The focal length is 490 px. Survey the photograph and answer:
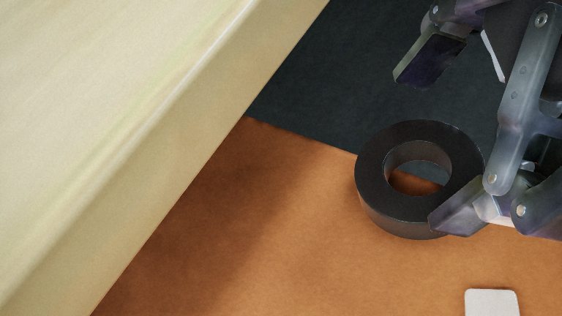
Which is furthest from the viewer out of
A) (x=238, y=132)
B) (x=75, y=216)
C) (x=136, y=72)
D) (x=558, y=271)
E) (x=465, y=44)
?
(x=238, y=132)

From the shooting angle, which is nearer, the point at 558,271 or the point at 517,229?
the point at 517,229

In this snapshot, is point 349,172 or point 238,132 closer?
point 349,172

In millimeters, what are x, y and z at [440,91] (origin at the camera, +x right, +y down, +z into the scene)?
(330, -138, 1013)

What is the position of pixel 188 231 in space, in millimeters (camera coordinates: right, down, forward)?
(-56, 44, 295)

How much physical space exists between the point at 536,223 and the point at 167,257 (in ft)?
0.658

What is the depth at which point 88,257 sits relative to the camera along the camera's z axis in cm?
12.3

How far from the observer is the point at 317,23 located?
1.246 metres

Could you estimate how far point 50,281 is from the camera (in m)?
0.116

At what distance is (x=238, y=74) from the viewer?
0.149m

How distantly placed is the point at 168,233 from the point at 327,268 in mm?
102

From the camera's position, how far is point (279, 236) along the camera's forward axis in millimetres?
276

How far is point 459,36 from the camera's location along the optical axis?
24.8 cm

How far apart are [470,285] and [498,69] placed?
0.103 metres

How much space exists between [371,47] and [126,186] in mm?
1080

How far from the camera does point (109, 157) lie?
0.402 ft

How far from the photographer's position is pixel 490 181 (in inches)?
7.16
